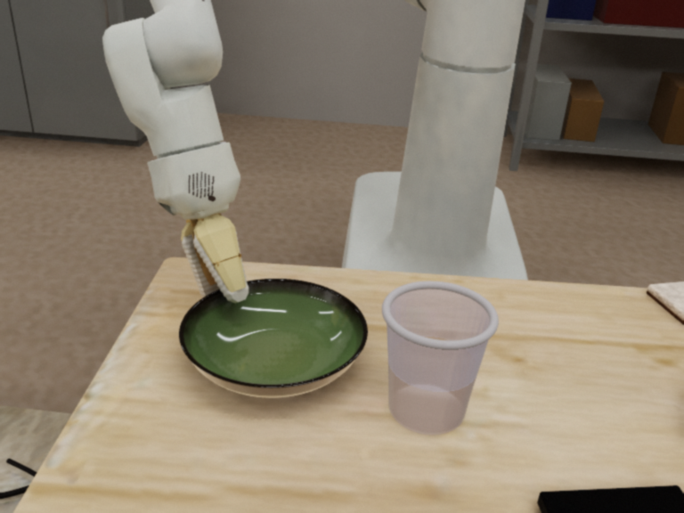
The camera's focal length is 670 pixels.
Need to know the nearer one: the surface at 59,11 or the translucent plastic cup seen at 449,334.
translucent plastic cup seen at 449,334

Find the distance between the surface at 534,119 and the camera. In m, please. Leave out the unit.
2.44

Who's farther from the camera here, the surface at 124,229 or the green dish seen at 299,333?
surface at 124,229

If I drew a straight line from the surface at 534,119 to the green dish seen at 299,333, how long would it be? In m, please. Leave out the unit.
1.93

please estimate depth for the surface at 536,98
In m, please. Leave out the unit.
2.40

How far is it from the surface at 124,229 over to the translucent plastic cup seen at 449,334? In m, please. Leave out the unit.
1.47

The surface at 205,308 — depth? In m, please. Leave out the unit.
0.75

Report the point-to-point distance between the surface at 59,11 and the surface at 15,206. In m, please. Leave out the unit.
0.71

